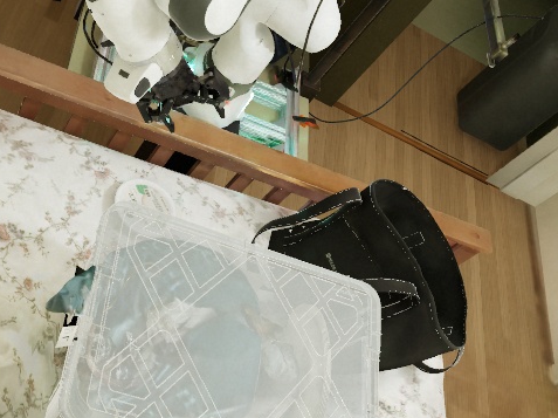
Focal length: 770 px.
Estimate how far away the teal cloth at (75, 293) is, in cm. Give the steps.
Physical size ≈ 4.5 cm
Endpoints: (66, 283), (87, 305)
Size in pixels = √((87 − 66)² + (305 − 283)²) = 30 px
Depth = focal length × physical size ÷ size in pixels = 770 × 4.5 ÷ 30 = 115.5 cm
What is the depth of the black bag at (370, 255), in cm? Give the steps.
Physical size ≈ 40.6 cm
Endpoints: (317, 202), (463, 348)
Size in pixels = √((463 − 317)² + (348 − 202)²) = 206 px
Depth = focal length × physical size ÷ size in pixels = 770 × 40.6 ÷ 206 = 151.8 cm
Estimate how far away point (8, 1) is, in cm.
276.8
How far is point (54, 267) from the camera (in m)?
1.479
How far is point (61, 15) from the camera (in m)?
2.859
